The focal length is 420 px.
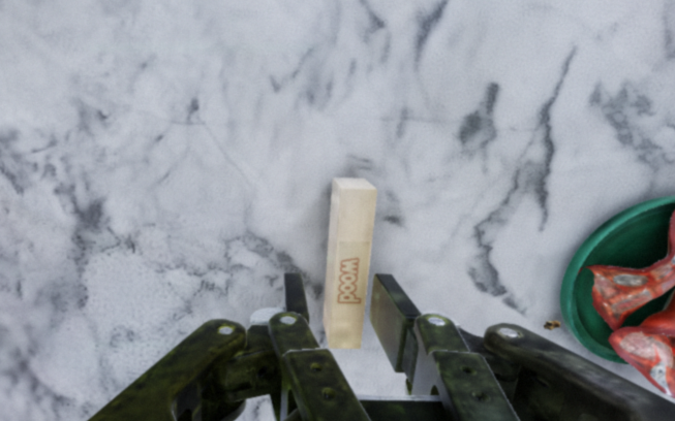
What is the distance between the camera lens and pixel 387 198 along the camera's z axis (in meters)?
0.202

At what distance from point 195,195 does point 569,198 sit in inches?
6.80

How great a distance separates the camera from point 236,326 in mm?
114

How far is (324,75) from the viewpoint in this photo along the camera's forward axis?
18.4cm

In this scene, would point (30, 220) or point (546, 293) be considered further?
point (546, 293)

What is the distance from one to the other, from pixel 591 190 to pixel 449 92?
0.083 metres

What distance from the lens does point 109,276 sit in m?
0.189

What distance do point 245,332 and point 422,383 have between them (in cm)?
5.0

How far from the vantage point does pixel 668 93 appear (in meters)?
0.210

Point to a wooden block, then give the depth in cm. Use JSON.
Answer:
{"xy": [346, 321], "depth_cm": 18.6}

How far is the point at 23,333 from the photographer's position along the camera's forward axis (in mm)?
189

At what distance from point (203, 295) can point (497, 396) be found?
14.9 cm

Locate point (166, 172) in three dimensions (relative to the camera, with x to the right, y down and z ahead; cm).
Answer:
(-7.9, -1.7, 18.2)

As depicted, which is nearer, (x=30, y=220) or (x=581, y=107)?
(x=30, y=220)

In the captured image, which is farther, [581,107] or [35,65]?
[581,107]

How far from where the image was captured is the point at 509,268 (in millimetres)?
220

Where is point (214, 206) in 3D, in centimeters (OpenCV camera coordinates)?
(-5.9, -0.1, 19.0)

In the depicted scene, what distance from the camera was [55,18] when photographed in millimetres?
161
